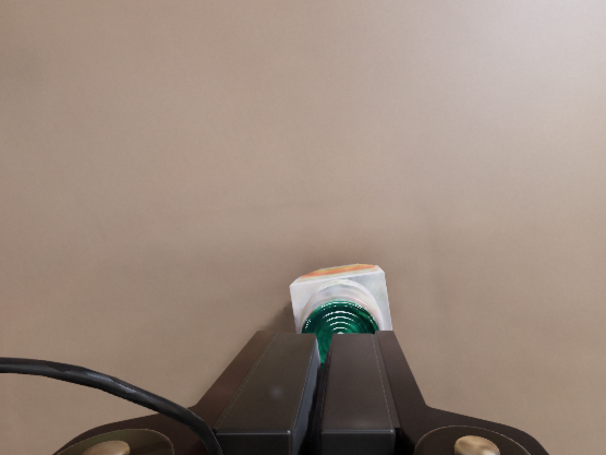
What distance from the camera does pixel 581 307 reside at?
180 mm

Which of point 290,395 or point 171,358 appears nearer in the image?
point 290,395

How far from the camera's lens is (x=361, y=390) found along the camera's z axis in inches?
2.39

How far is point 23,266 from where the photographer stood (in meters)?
0.213

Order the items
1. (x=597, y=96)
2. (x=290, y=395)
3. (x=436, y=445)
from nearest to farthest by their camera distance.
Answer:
1. (x=436, y=445)
2. (x=290, y=395)
3. (x=597, y=96)

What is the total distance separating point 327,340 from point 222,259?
0.101 metres

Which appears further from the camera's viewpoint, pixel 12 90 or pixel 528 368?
pixel 12 90

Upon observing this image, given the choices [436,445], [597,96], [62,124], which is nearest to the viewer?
[436,445]

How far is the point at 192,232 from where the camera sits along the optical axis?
0.203 m

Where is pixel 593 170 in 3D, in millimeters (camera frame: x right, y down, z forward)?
(145, -28, 180)

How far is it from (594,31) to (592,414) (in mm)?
192

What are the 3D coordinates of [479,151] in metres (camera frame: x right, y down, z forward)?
(0.088, -0.038, 0.186)

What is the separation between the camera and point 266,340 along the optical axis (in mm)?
90

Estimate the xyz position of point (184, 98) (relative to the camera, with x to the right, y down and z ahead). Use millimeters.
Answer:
(-57, -63, 203)

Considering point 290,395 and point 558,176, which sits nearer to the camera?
point 290,395

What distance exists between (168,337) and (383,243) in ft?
0.391

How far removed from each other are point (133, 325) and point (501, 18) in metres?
0.239

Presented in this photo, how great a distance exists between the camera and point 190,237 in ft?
0.666

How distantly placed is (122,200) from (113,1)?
0.318 feet

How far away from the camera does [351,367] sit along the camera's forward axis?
0.071m

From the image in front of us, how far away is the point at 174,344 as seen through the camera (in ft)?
0.670

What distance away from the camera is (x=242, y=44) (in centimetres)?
20.0

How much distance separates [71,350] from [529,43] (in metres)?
0.276
